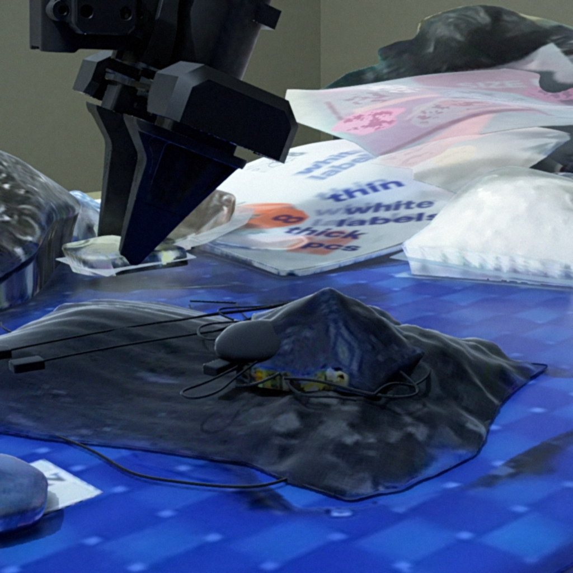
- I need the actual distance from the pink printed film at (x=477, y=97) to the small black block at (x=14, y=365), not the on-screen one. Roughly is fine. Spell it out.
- Fifty-eight centimetres
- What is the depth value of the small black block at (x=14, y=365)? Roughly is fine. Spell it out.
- Thirty-nine centimetres
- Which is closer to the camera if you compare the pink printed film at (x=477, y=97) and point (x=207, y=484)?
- Point (x=207, y=484)
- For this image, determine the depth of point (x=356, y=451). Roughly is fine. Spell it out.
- Thirty-three centimetres
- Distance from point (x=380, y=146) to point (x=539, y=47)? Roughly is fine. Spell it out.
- Twenty-eight centimetres
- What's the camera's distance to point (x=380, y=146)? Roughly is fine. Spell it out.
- Eighty centimetres
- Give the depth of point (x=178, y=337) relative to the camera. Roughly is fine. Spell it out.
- Forty-two centimetres
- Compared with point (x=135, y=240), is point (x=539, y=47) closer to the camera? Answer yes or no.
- No
